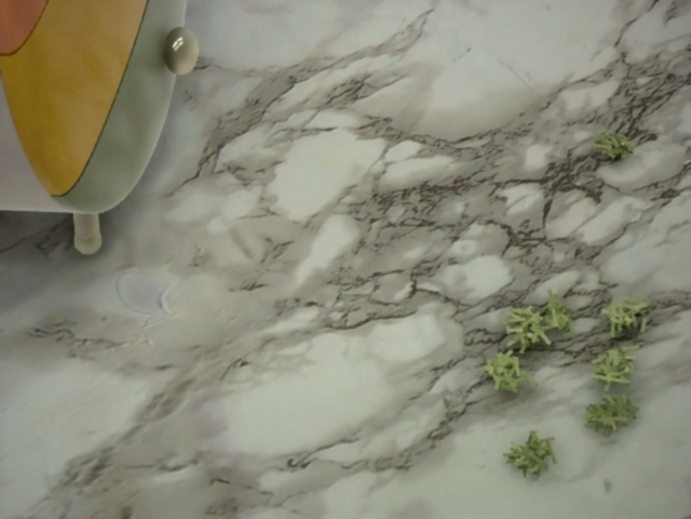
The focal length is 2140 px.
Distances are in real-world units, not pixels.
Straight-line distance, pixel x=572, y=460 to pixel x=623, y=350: 2.0 inches.
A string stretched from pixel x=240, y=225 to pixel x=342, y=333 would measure 3.1 inches.
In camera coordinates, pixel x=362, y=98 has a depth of 39.5 inches.
